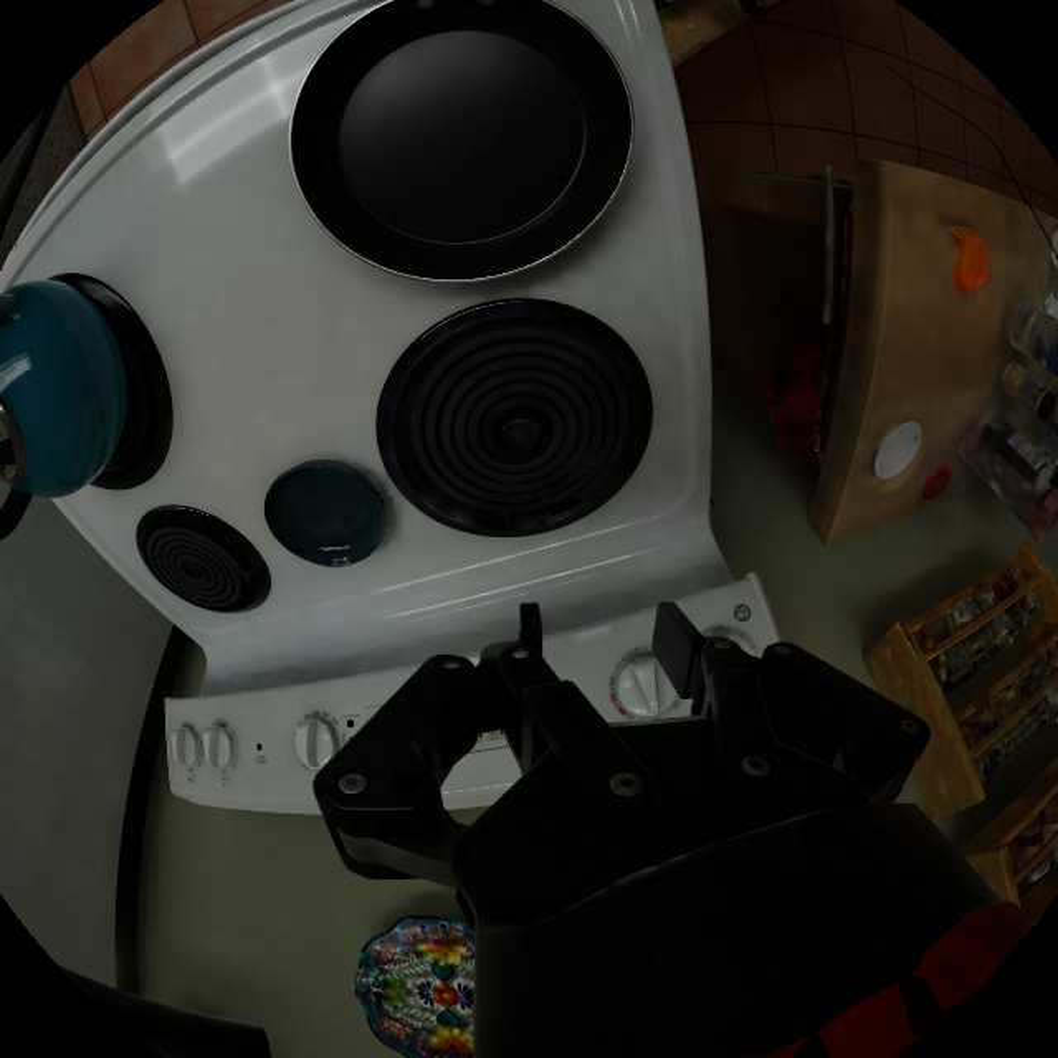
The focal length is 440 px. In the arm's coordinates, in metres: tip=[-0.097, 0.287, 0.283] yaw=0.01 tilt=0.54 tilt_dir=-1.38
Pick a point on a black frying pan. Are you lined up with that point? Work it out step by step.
Black frying pan: pixel (508, 88)
Going straight down, the gripper lands at: (524, 371)
Error right in the picture ≈ -0.017 m
Error up in the picture ≈ 0.217 m
Picture right, in the arm's axes = (cos(yaw), sin(yaw)) = (cos(0.01), sin(0.01)) = (1.000, 0.010)
Picture up, in the arm's axes = (-sin(yaw), cos(yaw)) = (-0.010, 1.000)
Move = error right * picture right + error up * picture up = -0.017 * (1.000, 0.010) + 0.217 * (-0.010, 1.000) = (-0.019, 0.217) m
Target = tip + move = (-0.097, 0.287) + (-0.019, 0.217) = (-0.116, 0.504) m
Distance to move = sqrt((-0.019)^2 + 0.217^2) = 0.218 m
Lined up (within 0.02 m)? 0.218 >= 0.02, so no
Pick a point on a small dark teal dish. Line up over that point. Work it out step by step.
Small dark teal dish: pixel (333, 508)
Going straight down, the gripper lands at: (524, 371)
Error right in the picture ≈ -0.187 m
Error up in the picture ≈ -0.132 m
Picture right, in the arm's axes = (cos(yaw), sin(yaw)) = (cos(0.01), sin(0.01)) = (1.000, 0.010)
Picture up, in the arm's axes = (-sin(yaw), cos(yaw)) = (-0.010, 1.000)
Move = error right * picture right + error up * picture up = -0.187 * (1.000, 0.010) + (-0.132) * (-0.010, 1.000) = (-0.186, -0.134) m
Target = tip + move = (-0.097, 0.287) + (-0.186, -0.134) = (-0.283, 0.153) m
Distance to move = sqrt((-0.186)^2 + (-0.134)^2) = 0.229 m
Lined up to begin with (within 0.02 m)? 0.229 >= 0.02, so no
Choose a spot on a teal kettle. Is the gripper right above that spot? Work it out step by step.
Teal kettle: pixel (61, 344)
Going straight down, the gripper lands at: (524, 371)
Error right in the picture ≈ -0.346 m
Error up in the picture ≈ 0.110 m
Picture right, in the arm's axes = (cos(yaw), sin(yaw)) = (cos(0.01), sin(0.01)) = (1.000, 0.010)
Picture up, in the arm's axes = (-sin(yaw), cos(yaw)) = (-0.010, 1.000)
Move = error right * picture right + error up * picture up = -0.346 * (1.000, 0.010) + 0.110 * (-0.010, 1.000) = (-0.347, 0.107) m
Target = tip + move = (-0.097, 0.287) + (-0.347, 0.107) = (-0.444, 0.394) m
Distance to move = sqrt((-0.347)^2 + 0.107^2) = 0.363 m
Lined up (within 0.02 m)? 0.363 >= 0.02, so no
